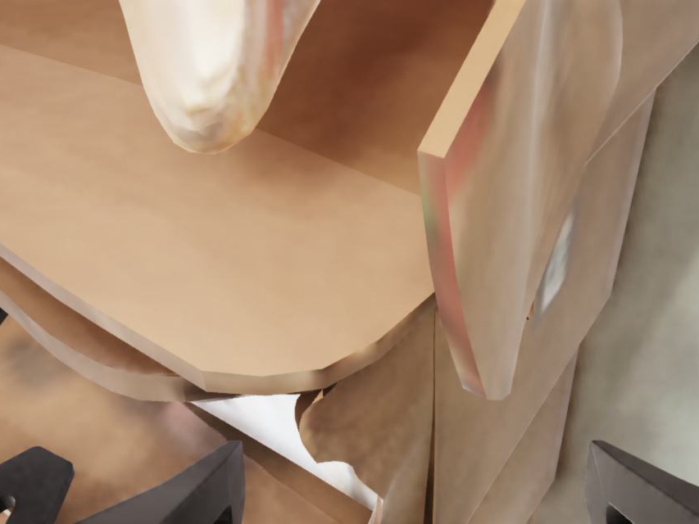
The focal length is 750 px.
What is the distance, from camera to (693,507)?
0.113 m

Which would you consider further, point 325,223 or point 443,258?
point 325,223

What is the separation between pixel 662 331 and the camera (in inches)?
11.29

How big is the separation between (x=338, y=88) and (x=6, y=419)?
161 millimetres

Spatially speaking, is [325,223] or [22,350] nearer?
[325,223]

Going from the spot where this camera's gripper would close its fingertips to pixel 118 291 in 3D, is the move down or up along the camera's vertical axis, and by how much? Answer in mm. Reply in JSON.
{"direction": "up", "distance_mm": 40}

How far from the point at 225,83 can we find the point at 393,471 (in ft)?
0.284

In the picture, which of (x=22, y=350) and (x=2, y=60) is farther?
(x=22, y=350)

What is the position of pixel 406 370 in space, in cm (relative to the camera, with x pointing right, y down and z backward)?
(1.1, 2.2, -14.8)

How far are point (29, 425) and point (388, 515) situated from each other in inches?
5.30

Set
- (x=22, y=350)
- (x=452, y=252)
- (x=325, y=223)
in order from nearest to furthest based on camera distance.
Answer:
1. (x=452, y=252)
2. (x=325, y=223)
3. (x=22, y=350)

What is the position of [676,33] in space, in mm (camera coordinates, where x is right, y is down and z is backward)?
(75, -52, -168)

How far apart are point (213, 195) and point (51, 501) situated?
0.108 metres

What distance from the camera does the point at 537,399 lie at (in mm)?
236

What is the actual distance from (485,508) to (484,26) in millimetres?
230

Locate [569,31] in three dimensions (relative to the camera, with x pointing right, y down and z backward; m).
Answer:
(0.034, -0.035, -0.113)

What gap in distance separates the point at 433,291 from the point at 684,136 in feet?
0.565

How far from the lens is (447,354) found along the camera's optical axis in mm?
160

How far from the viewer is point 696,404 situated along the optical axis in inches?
11.60

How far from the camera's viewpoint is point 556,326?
22.7cm

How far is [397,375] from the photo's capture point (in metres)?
0.146

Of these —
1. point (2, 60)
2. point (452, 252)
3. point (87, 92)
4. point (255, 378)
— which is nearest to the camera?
point (452, 252)

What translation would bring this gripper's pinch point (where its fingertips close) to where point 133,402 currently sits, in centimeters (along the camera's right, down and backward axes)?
(-8.4, 0.1, -8.1)

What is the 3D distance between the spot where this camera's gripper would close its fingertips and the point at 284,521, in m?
0.066

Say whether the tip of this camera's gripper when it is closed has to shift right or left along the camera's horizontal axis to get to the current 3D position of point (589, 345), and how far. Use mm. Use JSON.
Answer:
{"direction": "right", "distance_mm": 87}

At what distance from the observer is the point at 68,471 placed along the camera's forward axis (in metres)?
0.198

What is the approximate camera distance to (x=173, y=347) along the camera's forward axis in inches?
3.97
